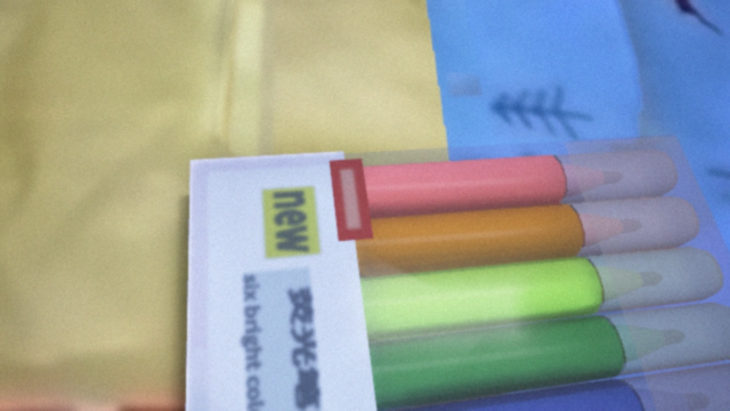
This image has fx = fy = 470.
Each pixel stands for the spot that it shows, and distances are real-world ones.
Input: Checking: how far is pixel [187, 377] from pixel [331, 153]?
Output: 6.1cm
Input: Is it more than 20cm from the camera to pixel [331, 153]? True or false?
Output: false
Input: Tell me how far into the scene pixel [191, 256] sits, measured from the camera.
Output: 10.6cm
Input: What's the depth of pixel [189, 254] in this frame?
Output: 10.6cm
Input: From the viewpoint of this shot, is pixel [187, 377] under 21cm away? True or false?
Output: true
